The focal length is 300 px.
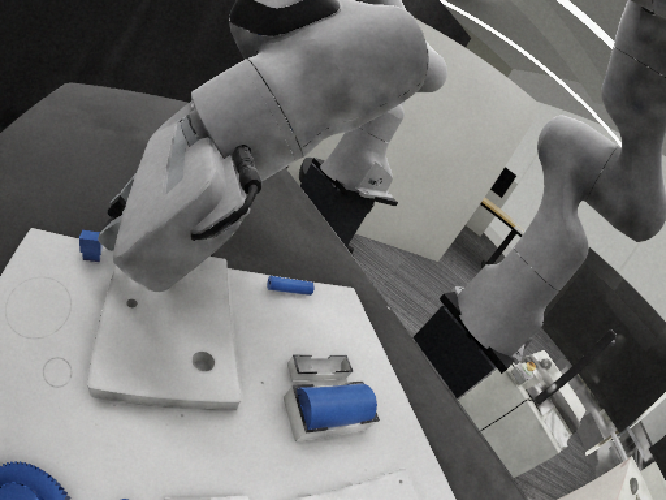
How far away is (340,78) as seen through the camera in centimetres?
16.5

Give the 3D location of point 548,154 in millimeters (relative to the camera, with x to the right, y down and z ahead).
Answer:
(332, -148, 357)

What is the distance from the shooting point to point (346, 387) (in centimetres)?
20.9

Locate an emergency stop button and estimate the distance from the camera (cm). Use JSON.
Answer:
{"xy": [526, 373], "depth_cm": 81.3}

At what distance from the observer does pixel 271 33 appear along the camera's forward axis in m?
0.168

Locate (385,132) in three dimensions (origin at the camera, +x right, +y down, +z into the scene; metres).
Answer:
(0.124, -0.277, 0.654)

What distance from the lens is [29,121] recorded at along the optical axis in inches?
11.59

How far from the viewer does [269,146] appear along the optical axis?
0.581 feet

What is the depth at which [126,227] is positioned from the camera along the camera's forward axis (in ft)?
0.450

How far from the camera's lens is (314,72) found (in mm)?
163

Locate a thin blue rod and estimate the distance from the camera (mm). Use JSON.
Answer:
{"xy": [292, 287], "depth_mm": 304}

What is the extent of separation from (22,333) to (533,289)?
57.8 centimetres

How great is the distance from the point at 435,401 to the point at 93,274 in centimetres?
36.2

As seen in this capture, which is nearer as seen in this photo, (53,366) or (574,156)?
(53,366)

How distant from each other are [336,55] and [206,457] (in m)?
0.267

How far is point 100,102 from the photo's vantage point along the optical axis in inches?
19.04

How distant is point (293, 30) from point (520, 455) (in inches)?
48.04

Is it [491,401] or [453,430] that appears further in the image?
[491,401]

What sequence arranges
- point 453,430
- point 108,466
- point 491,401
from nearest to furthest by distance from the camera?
point 108,466 → point 453,430 → point 491,401

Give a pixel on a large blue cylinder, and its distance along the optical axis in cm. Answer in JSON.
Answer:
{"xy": [316, 400], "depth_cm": 18.5}
